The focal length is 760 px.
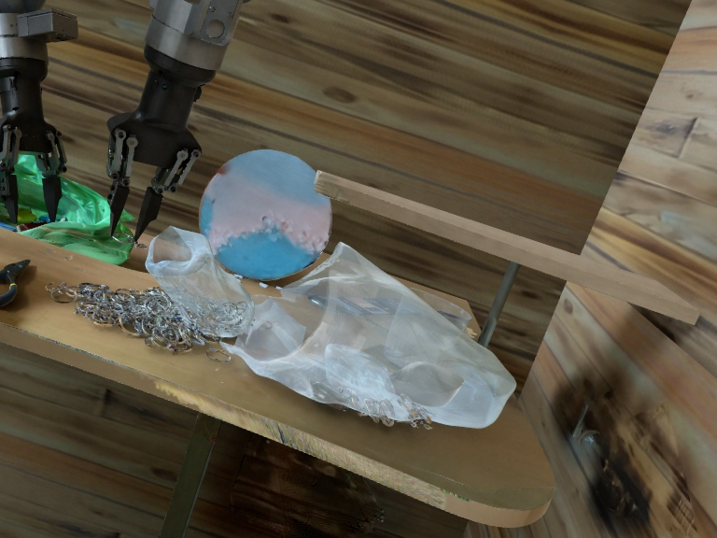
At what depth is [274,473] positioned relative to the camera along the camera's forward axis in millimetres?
1392

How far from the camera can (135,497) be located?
1.404 meters

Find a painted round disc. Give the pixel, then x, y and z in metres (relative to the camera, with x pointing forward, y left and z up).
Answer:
(288, 223), at (0.981, 0.092, 0.059)

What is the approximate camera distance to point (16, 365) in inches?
52.61

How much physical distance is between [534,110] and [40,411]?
1.014 m

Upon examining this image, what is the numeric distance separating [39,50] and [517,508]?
76.0 centimetres

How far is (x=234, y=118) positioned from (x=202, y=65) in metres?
0.559

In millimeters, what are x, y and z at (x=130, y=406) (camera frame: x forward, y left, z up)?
(1358, 415, -250)

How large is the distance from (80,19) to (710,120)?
945mm

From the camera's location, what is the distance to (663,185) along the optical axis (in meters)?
1.085

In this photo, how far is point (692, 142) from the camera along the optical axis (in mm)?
1044

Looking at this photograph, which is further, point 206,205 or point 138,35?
point 138,35

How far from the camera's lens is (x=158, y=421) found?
136.5 cm

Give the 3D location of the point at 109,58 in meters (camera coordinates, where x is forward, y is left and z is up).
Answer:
(1.214, 0.405, 0.343)

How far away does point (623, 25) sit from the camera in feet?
3.971

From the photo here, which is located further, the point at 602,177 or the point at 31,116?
the point at 602,177

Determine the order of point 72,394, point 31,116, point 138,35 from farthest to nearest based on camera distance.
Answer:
point 72,394 → point 138,35 → point 31,116

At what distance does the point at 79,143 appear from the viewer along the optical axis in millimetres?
1237
